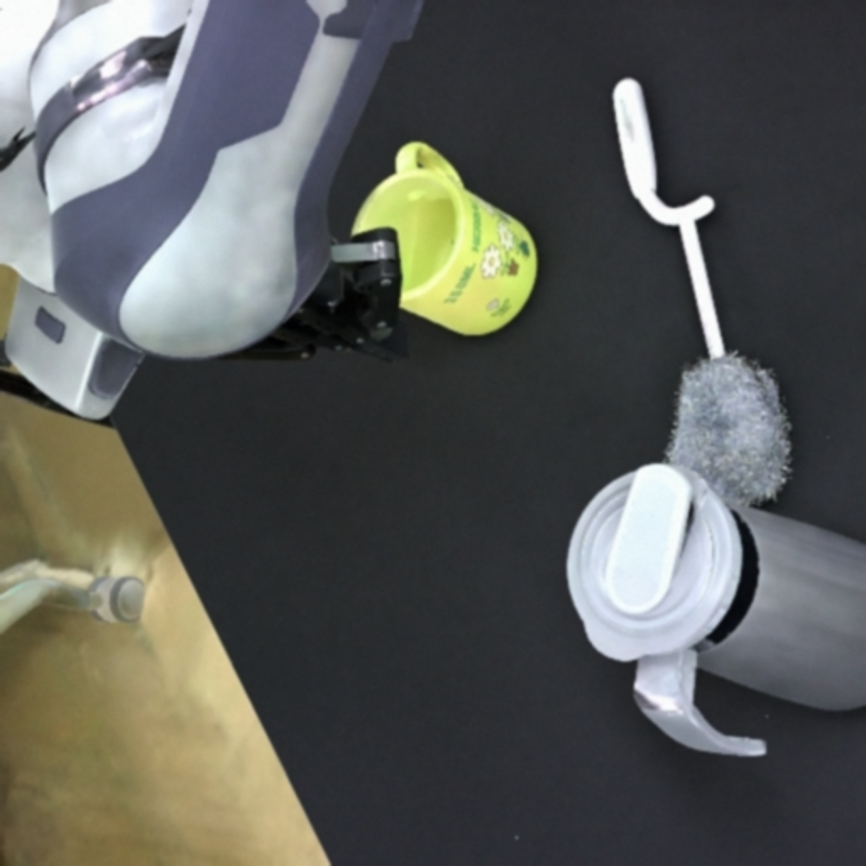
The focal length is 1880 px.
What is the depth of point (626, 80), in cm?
121.5
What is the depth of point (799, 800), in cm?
105.4
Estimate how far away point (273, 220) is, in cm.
64.3
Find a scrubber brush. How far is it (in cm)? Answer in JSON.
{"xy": [746, 430], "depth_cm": 106.8}
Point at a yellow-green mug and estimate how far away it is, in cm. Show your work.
Location: (504, 263)
Endpoints: (373, 191), (517, 314)
Apparent span = √((517 − 373)² + (314 − 191)²) = 189 px
Actual span ≈ 12.4 cm
Distance from the camera = focal length × actual span / apparent span = 1880 × 12.4 / 189 = 123.3 cm
